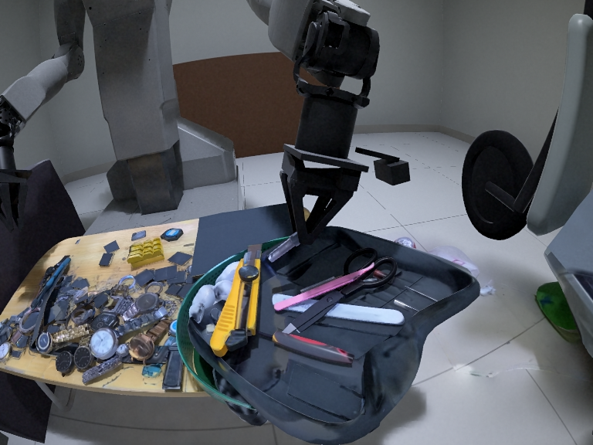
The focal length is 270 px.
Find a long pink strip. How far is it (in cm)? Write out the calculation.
Location: (330, 285)
Edge pixels: (274, 308), (372, 268)
Apparent size = √((372 - 274)² + (308 - 268)²) = 106 px
Real size ≈ 12.5 cm
Depth = focal length × real size / apparent size = 270 × 12.5 / 106 = 31.8 cm
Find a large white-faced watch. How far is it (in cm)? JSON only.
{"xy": [106, 342], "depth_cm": 27.8}
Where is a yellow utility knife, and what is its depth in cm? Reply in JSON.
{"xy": [247, 273], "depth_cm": 31.0}
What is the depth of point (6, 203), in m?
0.255
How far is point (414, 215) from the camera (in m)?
1.119
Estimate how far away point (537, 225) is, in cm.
46.5
